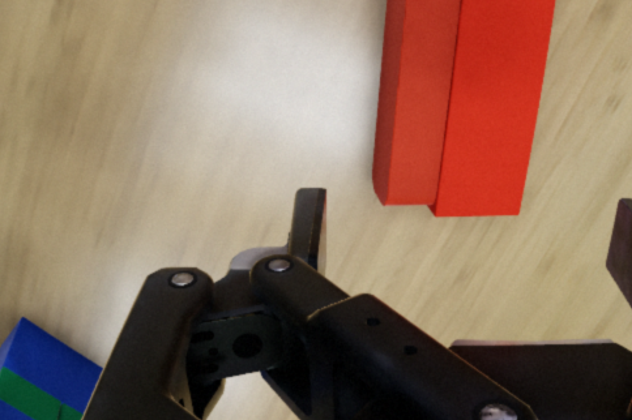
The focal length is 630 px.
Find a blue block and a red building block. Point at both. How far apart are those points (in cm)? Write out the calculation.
Blue block: at (79, 373), depth ≈ 27.3 cm
Red building block: at (436, 82), depth ≈ 22.9 cm
Gap across the image ≈ 20.4 cm
Depth gap = 27.3 − 22.9 = 4.4 cm
Total distance = √(gap across the image² + depth gap²) = √(20.4² + 4.4²) = 20.9 cm
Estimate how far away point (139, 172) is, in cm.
25.0
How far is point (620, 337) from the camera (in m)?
0.362
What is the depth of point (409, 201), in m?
0.252
